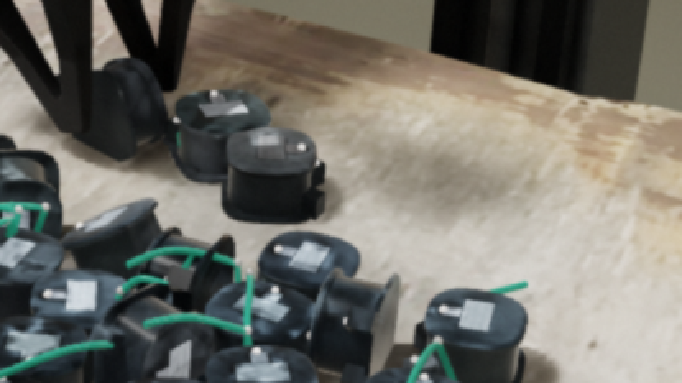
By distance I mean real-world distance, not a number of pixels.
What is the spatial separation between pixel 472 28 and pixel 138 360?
73.0 centimetres

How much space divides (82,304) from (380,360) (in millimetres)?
98

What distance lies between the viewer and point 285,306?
2.578ft

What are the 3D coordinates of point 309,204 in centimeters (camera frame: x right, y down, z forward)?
(-1.1, 0.5, 87.3)

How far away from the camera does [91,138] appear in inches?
35.71

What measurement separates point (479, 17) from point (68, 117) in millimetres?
596

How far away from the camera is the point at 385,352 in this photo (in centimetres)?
79.8

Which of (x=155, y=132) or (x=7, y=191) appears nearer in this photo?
(x=7, y=191)

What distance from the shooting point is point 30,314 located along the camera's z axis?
0.794 m

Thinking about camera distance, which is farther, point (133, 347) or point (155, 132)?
point (155, 132)

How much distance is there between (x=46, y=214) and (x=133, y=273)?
0.139 ft

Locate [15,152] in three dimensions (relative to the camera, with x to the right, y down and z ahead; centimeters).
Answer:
(-11.3, -1.4, 84.0)

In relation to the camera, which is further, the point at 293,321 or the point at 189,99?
the point at 189,99

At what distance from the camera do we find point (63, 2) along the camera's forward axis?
84.7 centimetres

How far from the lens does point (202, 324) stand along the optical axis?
0.768 meters

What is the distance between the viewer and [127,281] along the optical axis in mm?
782

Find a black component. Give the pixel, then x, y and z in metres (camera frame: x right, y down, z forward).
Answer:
(132, 96), at (-0.077, -0.035, 0.895)

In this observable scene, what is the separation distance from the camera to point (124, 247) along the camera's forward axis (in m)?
0.803
